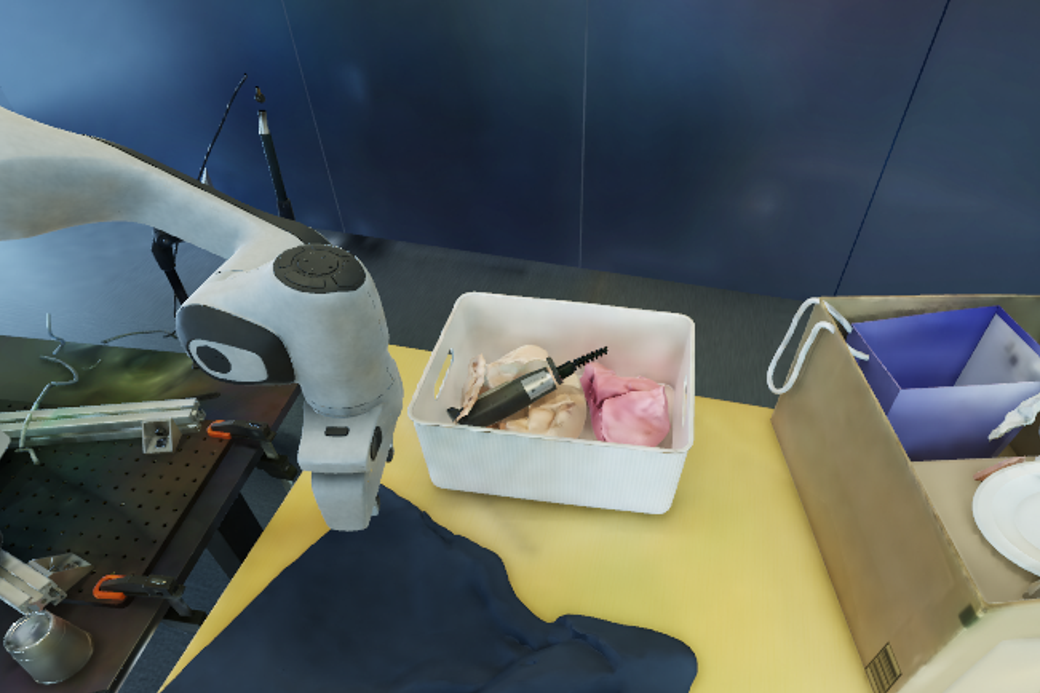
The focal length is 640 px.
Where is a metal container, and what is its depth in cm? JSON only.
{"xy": [51, 655], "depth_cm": 71.9}
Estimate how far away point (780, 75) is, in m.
2.065
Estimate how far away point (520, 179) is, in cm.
249.7
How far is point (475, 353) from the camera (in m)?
1.120
